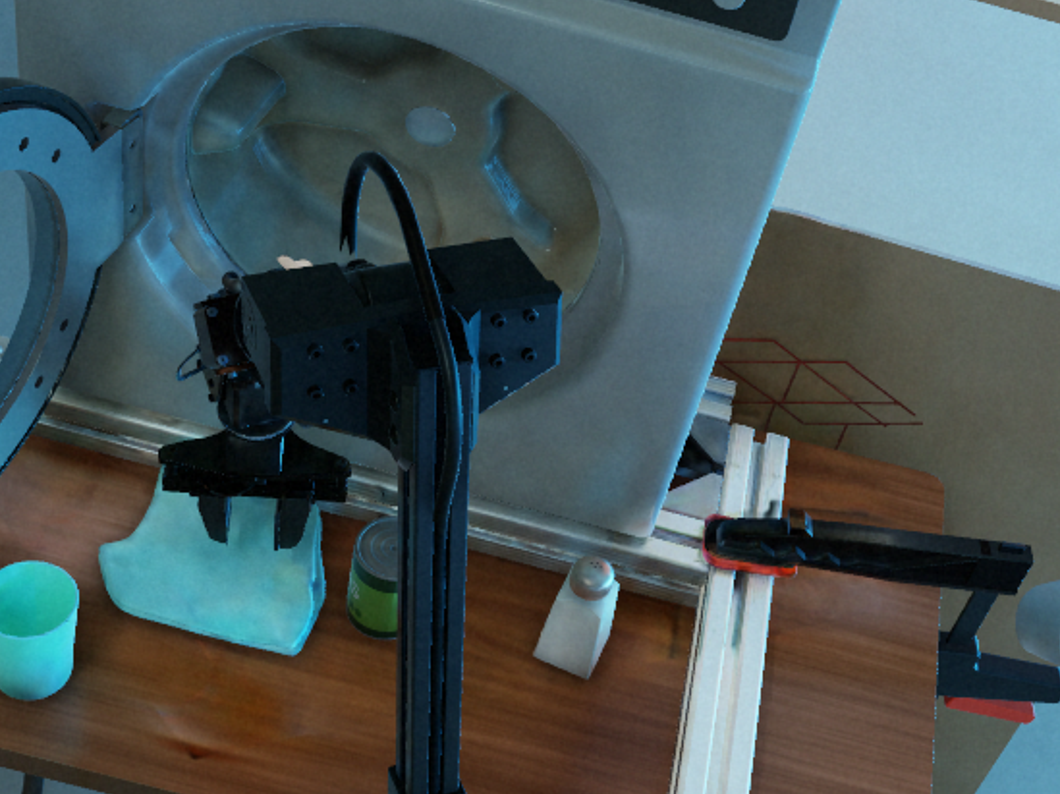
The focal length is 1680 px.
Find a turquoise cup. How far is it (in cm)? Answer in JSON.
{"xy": [41, 605], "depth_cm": 90.0}
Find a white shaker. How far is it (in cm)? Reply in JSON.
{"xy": [584, 603], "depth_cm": 94.8}
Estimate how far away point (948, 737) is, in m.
1.425
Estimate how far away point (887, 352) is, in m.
1.143
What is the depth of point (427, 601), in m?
0.608
